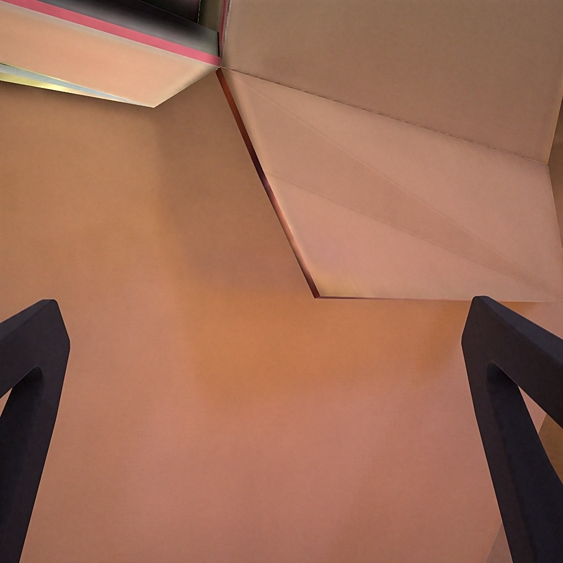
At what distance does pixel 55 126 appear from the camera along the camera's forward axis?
0.237m

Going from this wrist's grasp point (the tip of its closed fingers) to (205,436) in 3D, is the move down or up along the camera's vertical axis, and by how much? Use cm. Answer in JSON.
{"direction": "down", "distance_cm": 7.5}

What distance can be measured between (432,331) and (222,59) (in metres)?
0.238

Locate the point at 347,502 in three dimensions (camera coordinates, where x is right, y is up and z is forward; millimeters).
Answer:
(42, -140, 345)

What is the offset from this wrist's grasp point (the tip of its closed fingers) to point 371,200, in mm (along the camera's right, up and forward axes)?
(39, 40, 95)

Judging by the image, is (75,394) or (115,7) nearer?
(115,7)

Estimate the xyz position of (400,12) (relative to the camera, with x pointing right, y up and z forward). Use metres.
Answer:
(0.051, 0.115, 0.232)

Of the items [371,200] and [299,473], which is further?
[299,473]

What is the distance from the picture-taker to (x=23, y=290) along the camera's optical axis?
241 mm

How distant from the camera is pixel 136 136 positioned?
0.831 ft

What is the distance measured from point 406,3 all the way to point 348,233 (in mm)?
110

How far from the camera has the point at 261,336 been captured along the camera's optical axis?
299 mm

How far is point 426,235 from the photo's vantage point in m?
0.234

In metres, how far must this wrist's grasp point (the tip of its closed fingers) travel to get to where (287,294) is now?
0.182

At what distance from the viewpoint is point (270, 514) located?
0.319 meters

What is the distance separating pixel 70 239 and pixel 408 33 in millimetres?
176

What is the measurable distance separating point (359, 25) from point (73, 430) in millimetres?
222

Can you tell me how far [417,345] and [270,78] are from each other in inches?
8.50

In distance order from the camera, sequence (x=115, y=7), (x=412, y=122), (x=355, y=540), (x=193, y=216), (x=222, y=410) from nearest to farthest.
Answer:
(x=115, y=7) < (x=412, y=122) < (x=193, y=216) < (x=222, y=410) < (x=355, y=540)

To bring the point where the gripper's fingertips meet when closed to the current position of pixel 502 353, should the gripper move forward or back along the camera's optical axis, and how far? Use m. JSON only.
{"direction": "back", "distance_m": 0.018}

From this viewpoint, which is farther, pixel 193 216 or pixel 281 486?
pixel 281 486

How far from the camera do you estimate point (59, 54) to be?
18.8cm

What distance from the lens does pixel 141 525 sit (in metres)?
0.283

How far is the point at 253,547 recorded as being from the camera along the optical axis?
0.317m

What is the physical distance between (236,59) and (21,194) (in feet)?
0.384

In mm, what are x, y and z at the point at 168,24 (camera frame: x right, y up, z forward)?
(-35, 80, 170)

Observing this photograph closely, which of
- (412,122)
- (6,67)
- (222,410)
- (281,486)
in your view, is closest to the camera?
(6,67)
